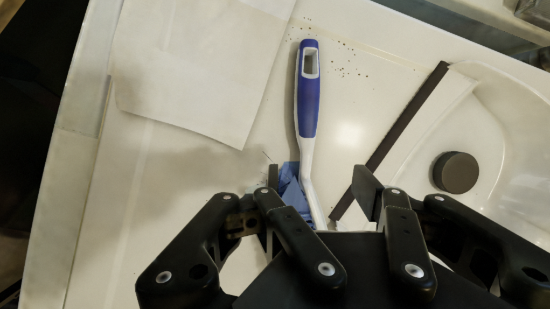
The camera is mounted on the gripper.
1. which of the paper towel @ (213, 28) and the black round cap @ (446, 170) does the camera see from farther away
black round cap
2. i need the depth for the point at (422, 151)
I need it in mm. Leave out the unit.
282
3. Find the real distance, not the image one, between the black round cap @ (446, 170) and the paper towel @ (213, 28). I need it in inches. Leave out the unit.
12.0
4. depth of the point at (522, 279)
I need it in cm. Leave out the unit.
7.0
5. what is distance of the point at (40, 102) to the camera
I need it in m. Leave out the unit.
1.042
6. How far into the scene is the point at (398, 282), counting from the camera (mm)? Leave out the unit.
66
